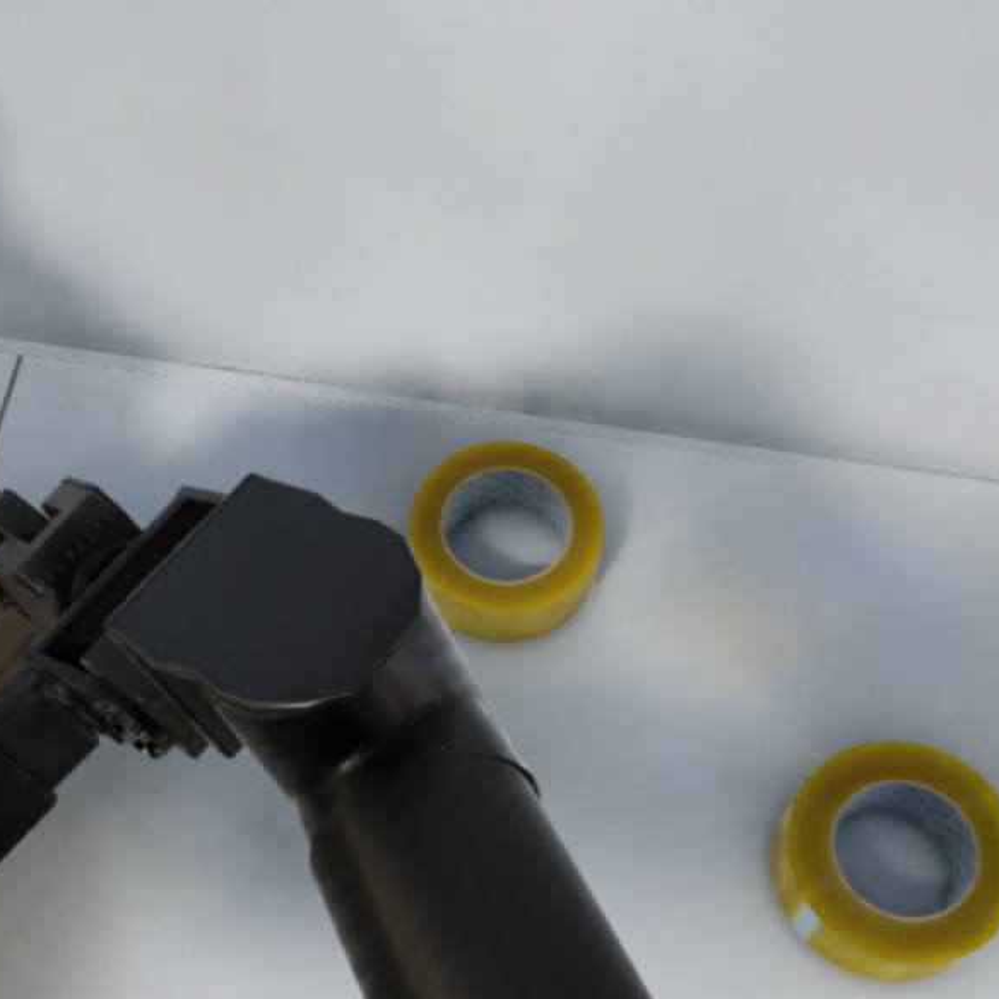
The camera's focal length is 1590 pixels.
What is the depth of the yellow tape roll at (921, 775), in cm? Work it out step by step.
Physical size ≈ 12.7 cm
Edges: (810, 776), (981, 947)
Size in the image = √((981 − 810)² + (947 − 776)²) = 242 px
Depth = focal length × physical size ÷ size in the image = 1590 × 12.7 ÷ 242 = 83.4 cm
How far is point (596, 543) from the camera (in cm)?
96.2
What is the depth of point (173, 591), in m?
0.512
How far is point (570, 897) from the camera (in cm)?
44.7
